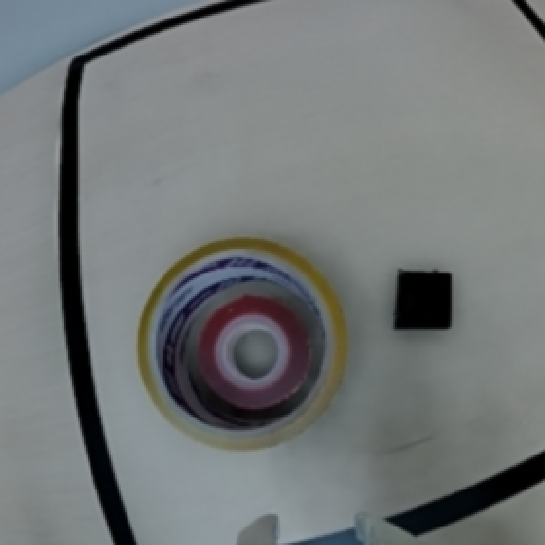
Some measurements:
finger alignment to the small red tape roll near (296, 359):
Left 8 millimetres, up 64 millimetres
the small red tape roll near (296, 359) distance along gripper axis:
42 millimetres
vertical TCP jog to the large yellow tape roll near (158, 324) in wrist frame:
Up 80 millimetres
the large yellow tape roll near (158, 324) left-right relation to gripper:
Left
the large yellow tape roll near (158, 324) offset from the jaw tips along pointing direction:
22 millimetres
